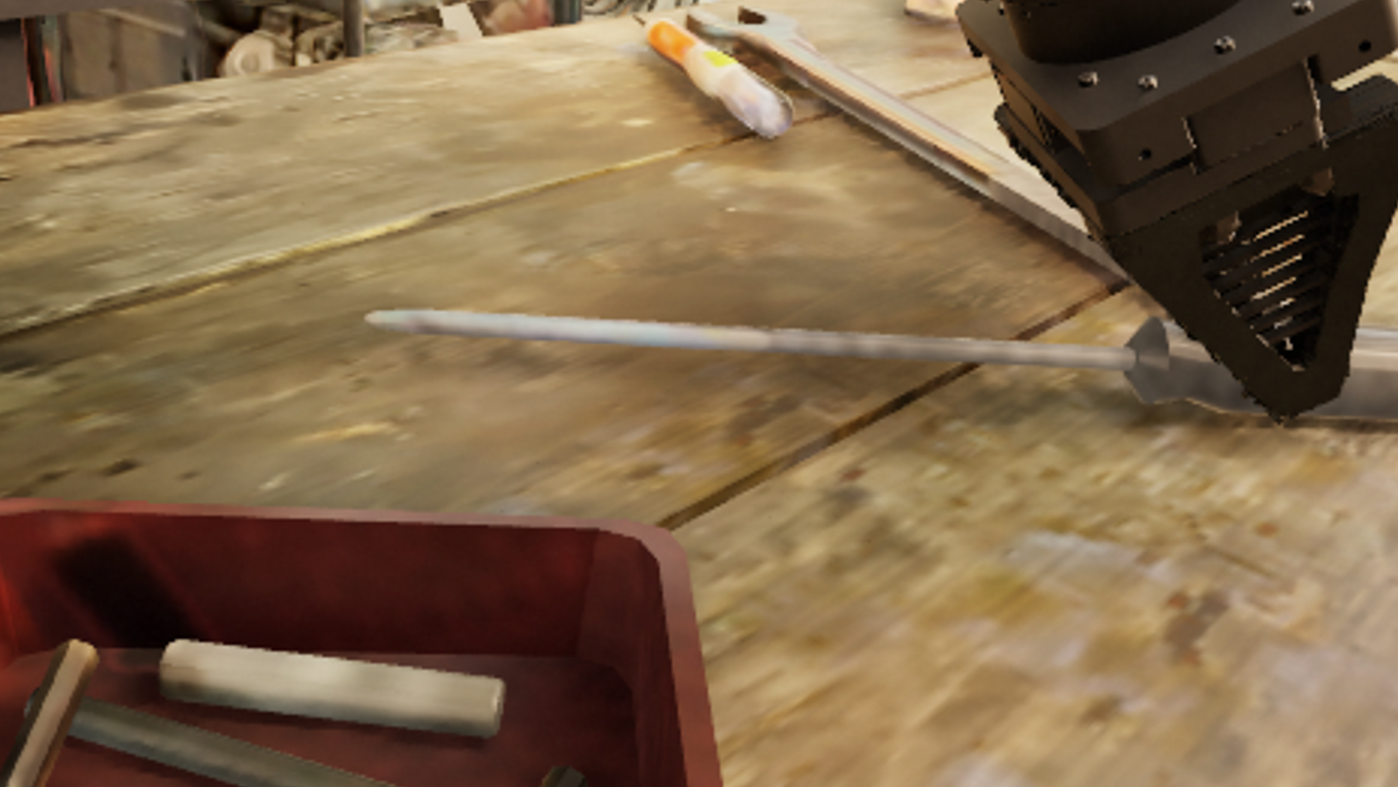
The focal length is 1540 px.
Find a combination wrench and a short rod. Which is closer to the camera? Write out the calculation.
Combination wrench: pixel (769, 46), depth ≈ 62.1 cm
Short rod: pixel (284, 679), depth ≈ 22.8 cm
Depths: 22.8 < 62.1
Closer to the camera: short rod
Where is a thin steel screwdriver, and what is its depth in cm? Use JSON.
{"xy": [1173, 372], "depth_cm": 36.5}
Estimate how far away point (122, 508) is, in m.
0.23
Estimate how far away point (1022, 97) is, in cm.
33.2
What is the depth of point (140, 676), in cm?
23.6
